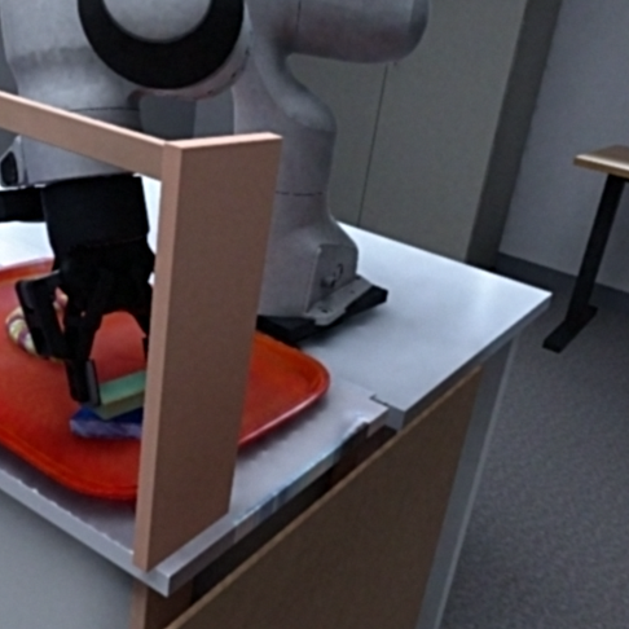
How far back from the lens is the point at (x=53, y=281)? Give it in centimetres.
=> 54.0cm
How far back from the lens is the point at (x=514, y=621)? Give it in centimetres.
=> 151.3cm
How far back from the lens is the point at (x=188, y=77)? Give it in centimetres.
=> 45.1cm
